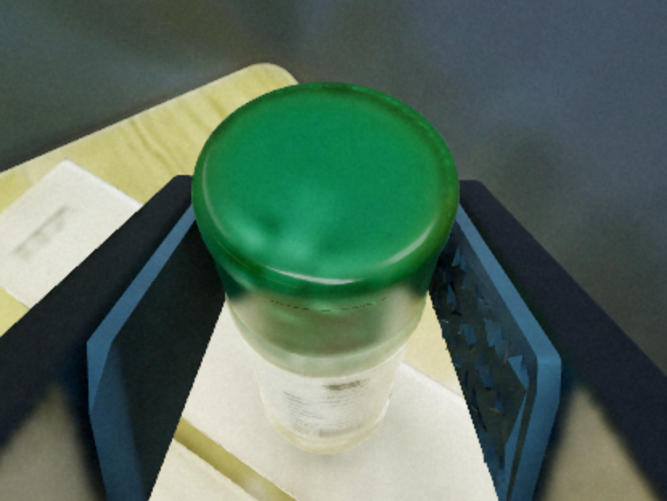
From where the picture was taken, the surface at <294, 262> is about six centimetres away.
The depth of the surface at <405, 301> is seven centimetres.
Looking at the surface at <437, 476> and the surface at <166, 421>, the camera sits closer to the surface at <166, 421>.
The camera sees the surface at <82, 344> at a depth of five centimetres.
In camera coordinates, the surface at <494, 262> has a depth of six centimetres.
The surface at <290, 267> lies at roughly six centimetres from the camera.
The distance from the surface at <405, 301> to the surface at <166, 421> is three centimetres.
